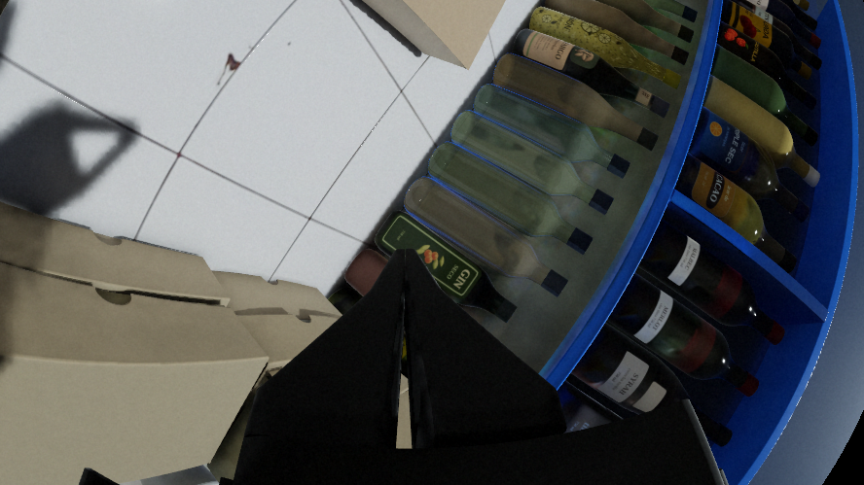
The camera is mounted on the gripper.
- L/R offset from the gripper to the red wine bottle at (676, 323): 34.9 centimetres to the right
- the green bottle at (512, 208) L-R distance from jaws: 15.9 centimetres to the right
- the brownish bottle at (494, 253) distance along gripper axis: 29.0 centimetres
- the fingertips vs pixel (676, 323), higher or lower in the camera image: higher
